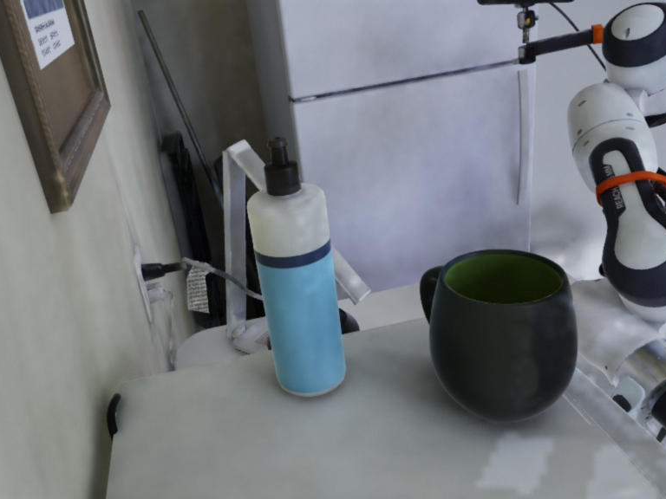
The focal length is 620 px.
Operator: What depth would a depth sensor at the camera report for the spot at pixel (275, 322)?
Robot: 493 mm from the camera.
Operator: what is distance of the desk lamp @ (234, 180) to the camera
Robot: The depth is 1018 mm.
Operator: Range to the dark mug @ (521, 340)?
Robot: Looks like 418 mm.
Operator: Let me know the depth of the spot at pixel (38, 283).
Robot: Approximately 425 mm.
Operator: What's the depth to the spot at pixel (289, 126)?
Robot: Around 1825 mm.
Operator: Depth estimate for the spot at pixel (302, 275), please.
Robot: 467 mm from the camera.
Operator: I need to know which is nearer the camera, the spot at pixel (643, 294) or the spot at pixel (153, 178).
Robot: The nearer one is the spot at pixel (643, 294).
